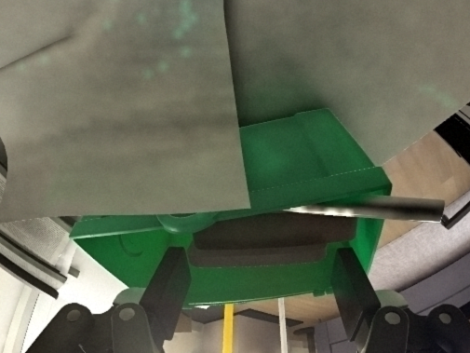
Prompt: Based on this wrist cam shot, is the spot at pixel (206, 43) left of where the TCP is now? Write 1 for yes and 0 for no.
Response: 1

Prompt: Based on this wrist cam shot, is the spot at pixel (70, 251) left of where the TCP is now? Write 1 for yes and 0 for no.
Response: 1

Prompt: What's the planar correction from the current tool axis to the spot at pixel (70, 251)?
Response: left 0.195 m, down 0.060 m

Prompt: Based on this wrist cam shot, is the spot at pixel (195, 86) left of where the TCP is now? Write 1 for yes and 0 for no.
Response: 1

